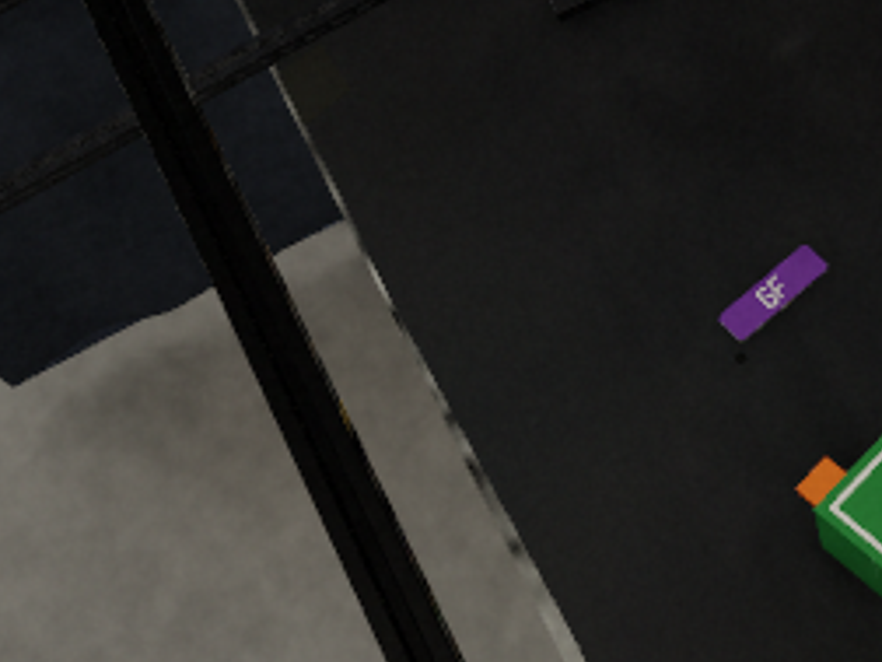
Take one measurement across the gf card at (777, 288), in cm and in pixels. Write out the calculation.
Physical size: about 8.4 cm
Endpoints: (728, 330), (817, 255)
Apparent size = sqrt((817 - 728)^2 + (330 - 255)^2) = 116 px
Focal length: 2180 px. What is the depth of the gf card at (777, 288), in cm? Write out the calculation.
Distance from the camera = focal length * physical size / apparent size = 2180 * 8.4 / 116 = 157.9 cm
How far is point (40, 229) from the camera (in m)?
2.250
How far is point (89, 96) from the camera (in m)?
2.076
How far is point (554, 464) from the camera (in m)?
1.572
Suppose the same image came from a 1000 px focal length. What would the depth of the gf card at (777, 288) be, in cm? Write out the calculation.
Distance from the camera = focal length * physical size / apparent size = 1000 * 8.4 / 116 = 72.4 cm
